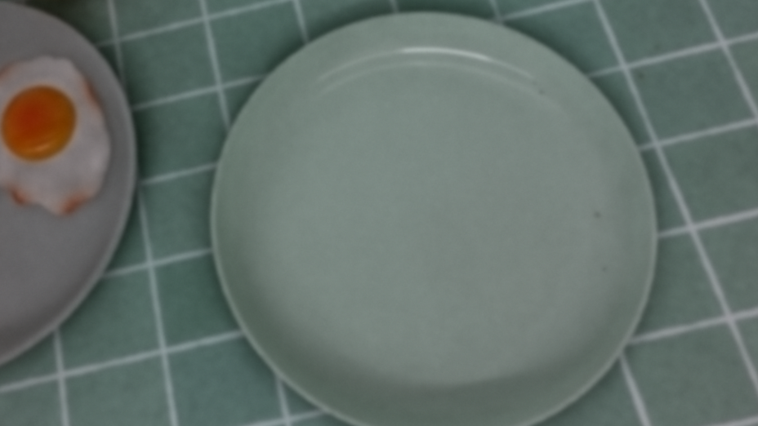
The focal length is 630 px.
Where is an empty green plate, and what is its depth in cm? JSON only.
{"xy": [429, 291], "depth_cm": 27.1}
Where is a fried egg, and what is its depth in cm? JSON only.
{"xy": [62, 119], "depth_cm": 29.3}
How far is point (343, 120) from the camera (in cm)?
29.6
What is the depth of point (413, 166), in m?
0.287
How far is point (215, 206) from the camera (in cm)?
26.9
